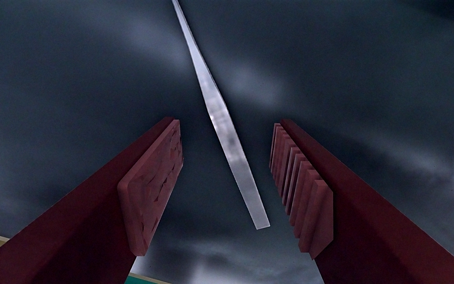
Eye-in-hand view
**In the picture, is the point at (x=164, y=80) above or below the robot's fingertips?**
above

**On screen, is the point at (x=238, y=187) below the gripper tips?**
yes

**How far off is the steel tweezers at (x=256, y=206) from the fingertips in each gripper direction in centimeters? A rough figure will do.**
right: 2 centimeters, down: 4 centimeters, forward: 1 centimeter

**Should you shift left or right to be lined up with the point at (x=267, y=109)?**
right

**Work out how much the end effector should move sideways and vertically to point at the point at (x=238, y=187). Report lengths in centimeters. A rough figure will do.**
right: 1 centimeter, down: 3 centimeters

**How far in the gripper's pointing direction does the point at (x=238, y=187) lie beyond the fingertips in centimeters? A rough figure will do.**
approximately 1 centimeter

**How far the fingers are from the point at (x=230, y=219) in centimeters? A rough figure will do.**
approximately 6 centimeters

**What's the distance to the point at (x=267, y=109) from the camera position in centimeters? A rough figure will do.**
approximately 9 centimeters

